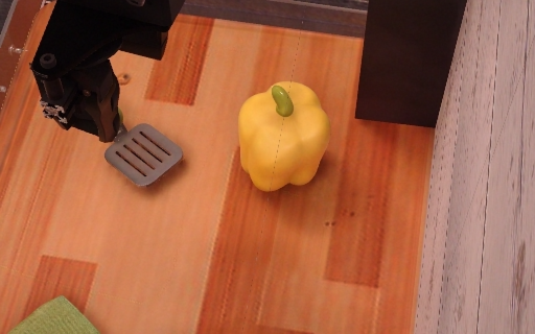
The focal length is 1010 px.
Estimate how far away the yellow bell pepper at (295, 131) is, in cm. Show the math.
Real span ≈ 5.0 cm
Opposite edges: (239, 143), (331, 125)
Apparent span = √((331 - 239)² + (143 - 125)²) = 94 px
Distance from the camera = focal length × real span / apparent span = 1010 × 5.0 / 94 = 53.7 cm
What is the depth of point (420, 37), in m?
0.512
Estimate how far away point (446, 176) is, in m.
0.452
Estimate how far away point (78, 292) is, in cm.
52.8
